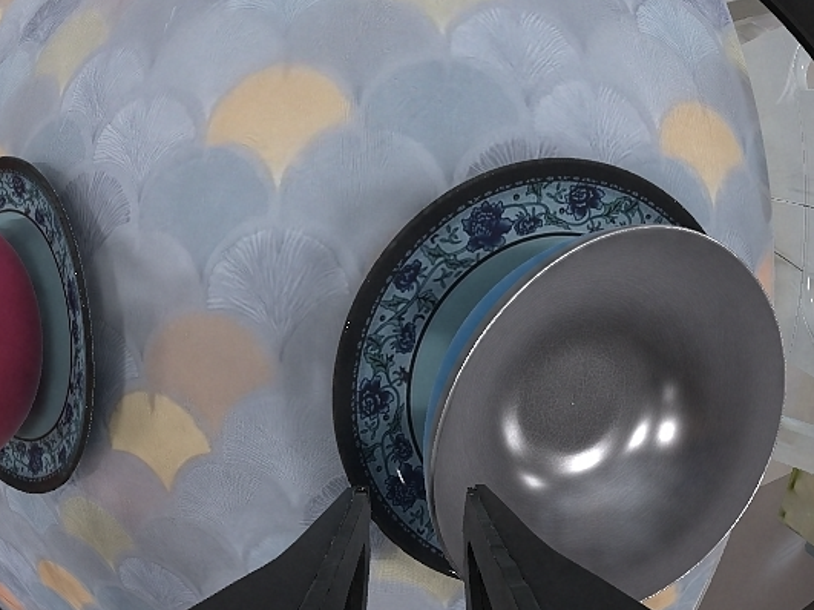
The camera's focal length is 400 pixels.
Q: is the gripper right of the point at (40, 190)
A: Yep
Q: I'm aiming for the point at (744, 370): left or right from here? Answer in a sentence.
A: Compared with the jaws, the point at (744, 370) is off to the right.
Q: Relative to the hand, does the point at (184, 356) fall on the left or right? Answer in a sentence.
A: The side of the gripper that the point at (184, 356) is on is the left.
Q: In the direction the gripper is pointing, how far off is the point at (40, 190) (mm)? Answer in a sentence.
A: The approach-axis offset between the TCP and the point at (40, 190) is 61 millimetres.
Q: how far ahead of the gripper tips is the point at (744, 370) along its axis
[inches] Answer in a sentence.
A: To be level with the point at (744, 370), the gripper must still advance 1.1 inches.
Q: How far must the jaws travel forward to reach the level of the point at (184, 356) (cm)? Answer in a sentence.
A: Projected onto the approach axis, the distance from the fingertips to the point at (184, 356) comes to 6.5 centimetres.
